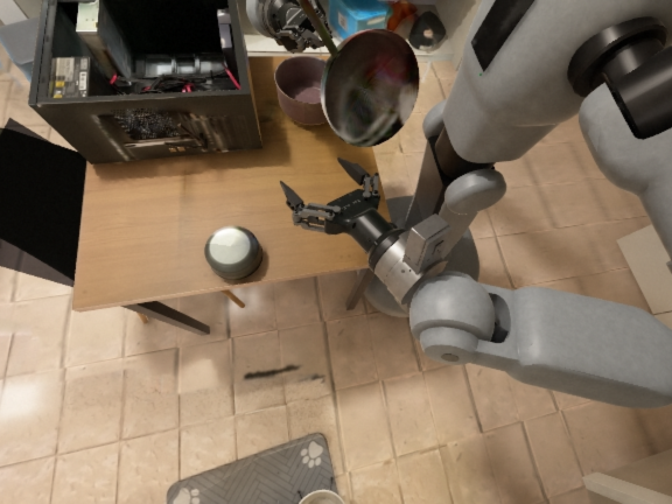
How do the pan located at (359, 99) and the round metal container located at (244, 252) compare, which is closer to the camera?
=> the pan
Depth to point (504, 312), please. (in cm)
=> 34 cm
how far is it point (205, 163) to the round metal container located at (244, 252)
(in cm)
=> 31 cm
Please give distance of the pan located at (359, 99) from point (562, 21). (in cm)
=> 33 cm
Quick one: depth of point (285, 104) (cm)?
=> 90 cm
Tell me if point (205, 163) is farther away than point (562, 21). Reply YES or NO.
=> YES
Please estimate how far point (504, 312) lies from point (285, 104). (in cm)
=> 80 cm
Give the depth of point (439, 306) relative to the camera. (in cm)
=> 32 cm
